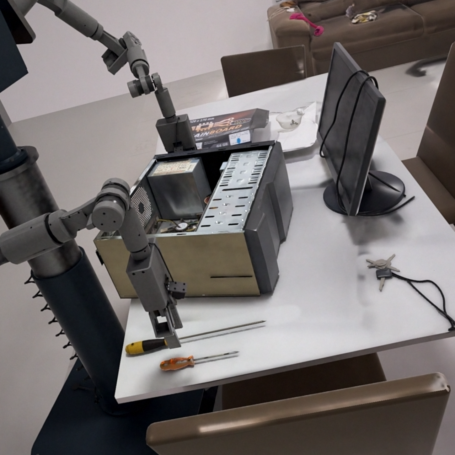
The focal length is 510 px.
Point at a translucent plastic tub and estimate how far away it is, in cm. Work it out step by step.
Position in the image: (286, 118)
Edges: (278, 122), (301, 117)
Size in the image = √((301 − 278)² + (122 − 117)²) = 24 px
Physical size ≈ 8.2 cm
Distance = focal length × physical size / size in the image = 510 × 8.2 / 24 = 174.2 cm
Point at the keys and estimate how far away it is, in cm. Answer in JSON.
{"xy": [383, 265], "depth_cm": 114.0}
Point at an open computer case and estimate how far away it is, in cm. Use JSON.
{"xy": [229, 185], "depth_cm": 127.7}
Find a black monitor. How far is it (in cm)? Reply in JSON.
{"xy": [342, 150], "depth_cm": 128.9}
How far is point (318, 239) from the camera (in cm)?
128.6
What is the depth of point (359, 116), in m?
1.162
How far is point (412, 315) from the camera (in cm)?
100.9
